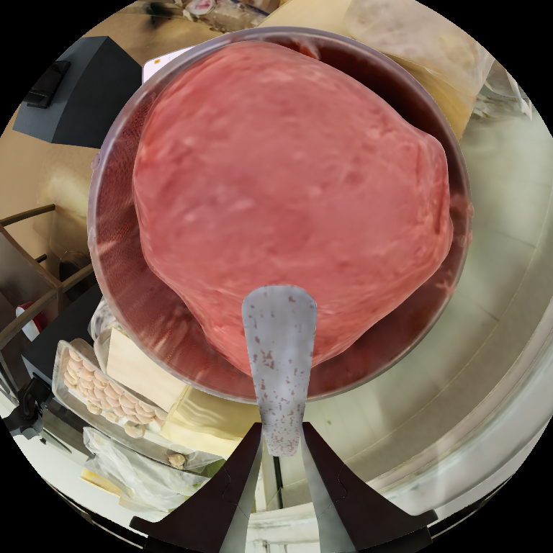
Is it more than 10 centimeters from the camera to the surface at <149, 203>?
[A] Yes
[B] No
B
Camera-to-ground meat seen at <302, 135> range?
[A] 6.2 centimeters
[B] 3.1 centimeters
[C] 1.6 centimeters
A
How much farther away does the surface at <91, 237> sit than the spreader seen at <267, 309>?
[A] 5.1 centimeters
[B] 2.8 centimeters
B
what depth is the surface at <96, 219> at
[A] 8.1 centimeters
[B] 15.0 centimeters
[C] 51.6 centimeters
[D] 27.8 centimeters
A
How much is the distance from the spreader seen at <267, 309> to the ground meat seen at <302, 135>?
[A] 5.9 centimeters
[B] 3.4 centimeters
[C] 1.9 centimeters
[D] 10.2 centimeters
A
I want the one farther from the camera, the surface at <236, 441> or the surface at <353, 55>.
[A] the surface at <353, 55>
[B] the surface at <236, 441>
B
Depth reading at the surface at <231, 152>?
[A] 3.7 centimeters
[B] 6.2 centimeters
B
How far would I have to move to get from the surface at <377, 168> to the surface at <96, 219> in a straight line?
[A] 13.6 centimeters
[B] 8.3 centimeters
A
